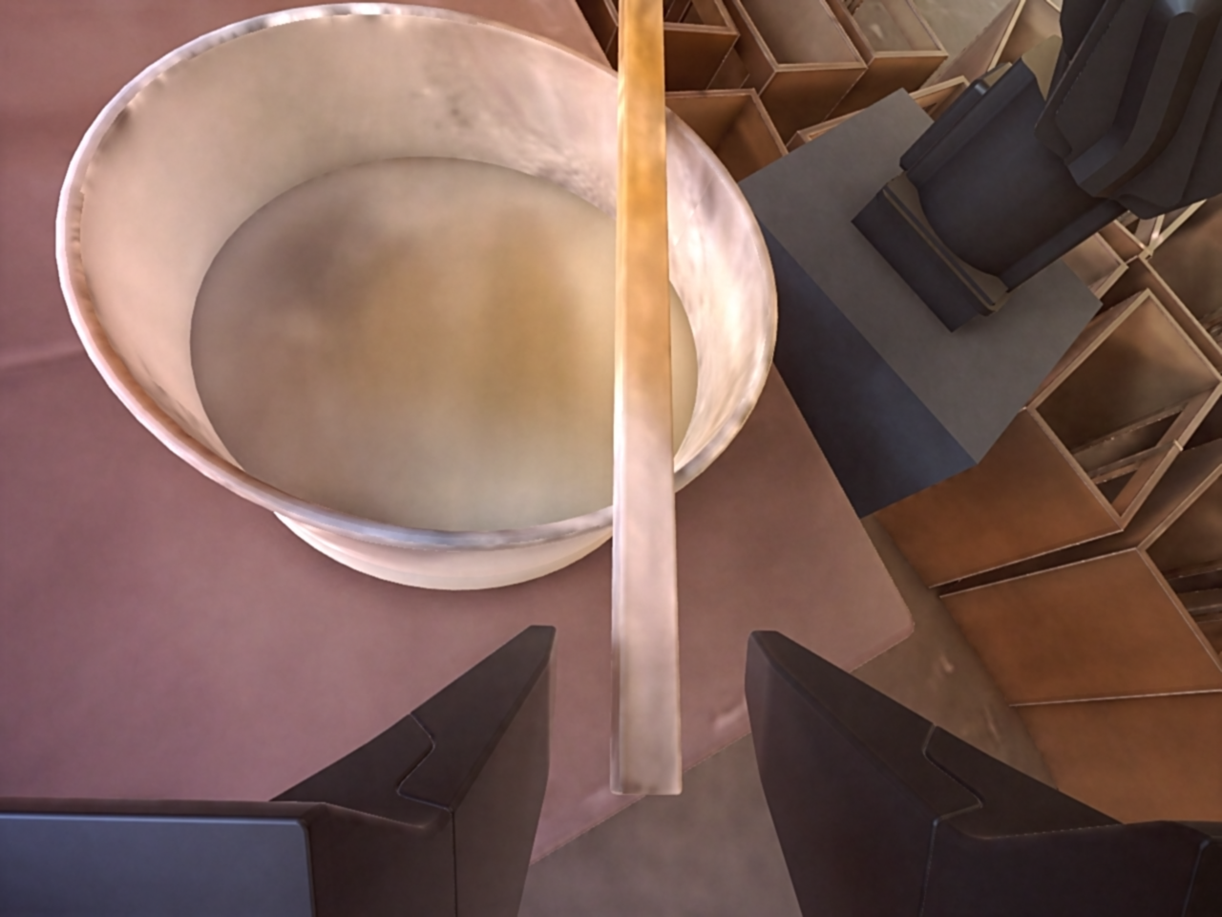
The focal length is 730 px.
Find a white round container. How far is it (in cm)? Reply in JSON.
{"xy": [427, 181], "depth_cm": 18.4}
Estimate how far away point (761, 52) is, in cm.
63.2
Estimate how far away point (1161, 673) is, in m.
0.576
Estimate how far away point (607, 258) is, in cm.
19.5
